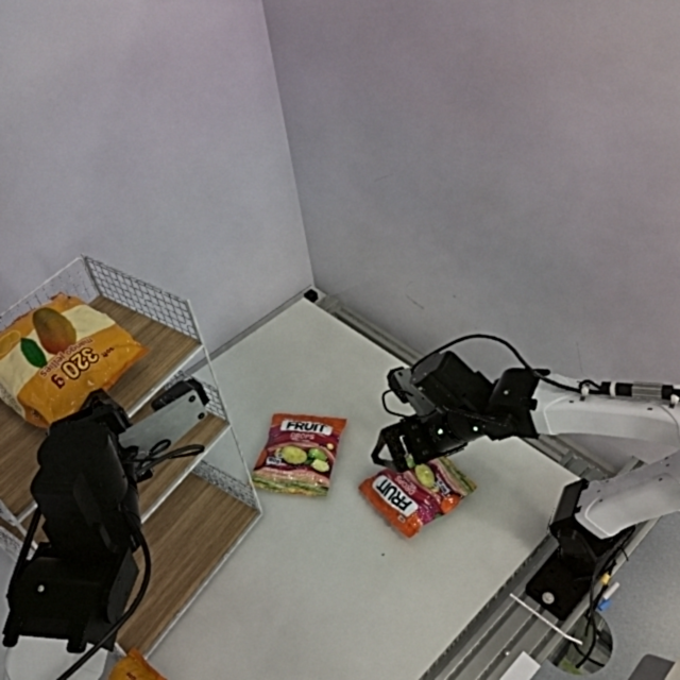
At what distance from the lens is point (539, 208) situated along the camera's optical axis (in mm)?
995

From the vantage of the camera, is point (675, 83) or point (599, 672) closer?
point (675, 83)

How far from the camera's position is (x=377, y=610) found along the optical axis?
103.8 cm

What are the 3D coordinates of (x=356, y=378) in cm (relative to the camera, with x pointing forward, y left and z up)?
(136.2, -3.2, -7.6)

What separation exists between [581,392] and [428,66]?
0.507 m

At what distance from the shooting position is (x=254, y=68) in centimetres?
120.2

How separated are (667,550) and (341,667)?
51.6 cm

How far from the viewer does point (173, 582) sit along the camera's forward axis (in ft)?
3.558

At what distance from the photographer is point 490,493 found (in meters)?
1.158

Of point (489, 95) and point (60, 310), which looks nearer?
point (60, 310)

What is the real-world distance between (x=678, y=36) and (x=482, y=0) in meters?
0.246

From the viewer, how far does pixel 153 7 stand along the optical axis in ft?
3.369

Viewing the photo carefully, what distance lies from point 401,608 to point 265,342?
0.627 metres

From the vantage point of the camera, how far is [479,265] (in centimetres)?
115.6

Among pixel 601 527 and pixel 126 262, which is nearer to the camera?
pixel 601 527

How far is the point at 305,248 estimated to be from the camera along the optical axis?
151.5cm

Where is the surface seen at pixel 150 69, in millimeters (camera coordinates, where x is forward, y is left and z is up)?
(1069, 292, 416)
